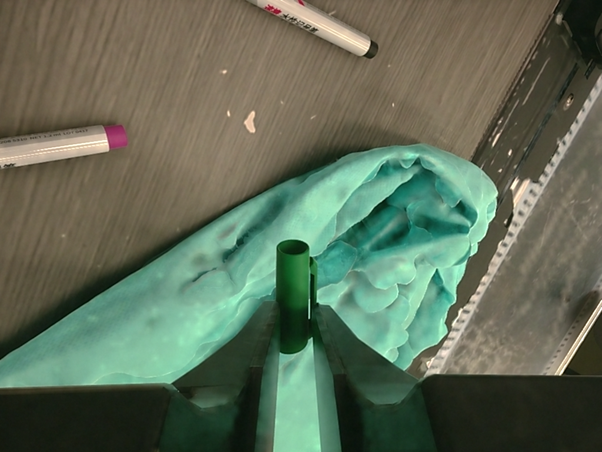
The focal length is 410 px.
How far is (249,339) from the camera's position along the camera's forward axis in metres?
0.102

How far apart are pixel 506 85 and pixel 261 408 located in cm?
31.0

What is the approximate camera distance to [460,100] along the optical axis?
283mm

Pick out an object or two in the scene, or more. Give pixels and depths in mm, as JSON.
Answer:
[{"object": "white pen", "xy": [330, 26], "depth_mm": 193}, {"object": "green pen cap", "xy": [287, 264], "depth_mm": 129}]

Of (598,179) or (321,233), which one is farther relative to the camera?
(598,179)

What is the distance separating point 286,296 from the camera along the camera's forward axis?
0.134 m

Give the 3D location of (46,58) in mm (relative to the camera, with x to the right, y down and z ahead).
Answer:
(-91, -60, 147)

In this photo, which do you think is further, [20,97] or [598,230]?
[598,230]

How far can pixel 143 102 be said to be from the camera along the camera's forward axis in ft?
0.559

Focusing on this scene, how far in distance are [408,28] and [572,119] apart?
23.0 cm

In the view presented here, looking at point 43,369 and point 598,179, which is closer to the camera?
point 43,369

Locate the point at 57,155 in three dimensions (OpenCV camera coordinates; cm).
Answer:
(-9.0, -2.6, 15.2)

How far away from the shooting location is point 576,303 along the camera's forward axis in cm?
61.7

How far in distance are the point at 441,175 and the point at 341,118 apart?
0.207 feet

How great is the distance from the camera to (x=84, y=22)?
0.149 meters

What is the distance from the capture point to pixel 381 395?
66 millimetres

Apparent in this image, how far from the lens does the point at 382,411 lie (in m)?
0.051

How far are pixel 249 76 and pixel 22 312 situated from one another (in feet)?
0.474
